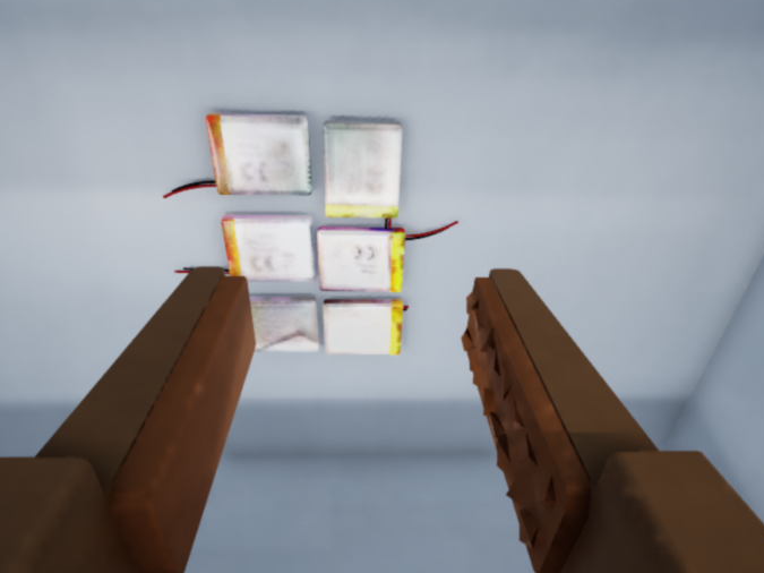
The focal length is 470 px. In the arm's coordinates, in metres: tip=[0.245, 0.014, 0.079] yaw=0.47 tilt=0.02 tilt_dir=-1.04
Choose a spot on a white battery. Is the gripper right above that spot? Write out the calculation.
White battery: at (342, 257)
Going straight down, the gripper lands at: (359, 160)
Offset right in the picture ≈ -0.006 m
Offset up in the picture ≈ -0.031 m
Picture right, in the arm's axes = (cos(yaw), sin(yaw)) = (cos(0.47), sin(0.47)) = (0.892, 0.453)
Picture up, in the arm's axes = (-sin(yaw), cos(yaw)) = (-0.453, 0.892)
Move = offset right × picture right + offset up × picture up = -0.006 × (0.892, 0.453) + (-0.031) × (-0.453, 0.892) = (0.009, -0.030) m
New position = tip + move = (0.245, 0.014) + (0.009, -0.030) = (0.254, -0.016) m
Length of the move = √(0.009² + (-0.030)²) = 0.031 m
Lined up (within 0.02 m)? 0.031 ≥ 0.02, so no
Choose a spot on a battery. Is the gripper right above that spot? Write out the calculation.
Battery: at (265, 255)
Going straight down, the gripper lands at: (359, 160)
Offset right in the picture ≈ -0.030 m
Offset up in the picture ≈ -0.030 m
Picture right, in the arm's axes = (cos(yaw), sin(yaw)) = (cos(0.47), sin(0.47)) = (0.892, 0.453)
Picture up, in the arm's axes = (-sin(yaw), cos(yaw)) = (-0.453, 0.892)
Move = offset right × picture right + offset up × picture up = -0.030 × (0.892, 0.453) + (-0.030) × (-0.453, 0.892) = (-0.013, -0.040) m
New position = tip + move = (0.245, 0.014) + (-0.013, -0.040) = (0.232, -0.026) m
Length of the move = √((-0.013)² + (-0.040)²) = 0.042 m
Lined up (within 0.02 m)? 0.042 ≥ 0.02, so no
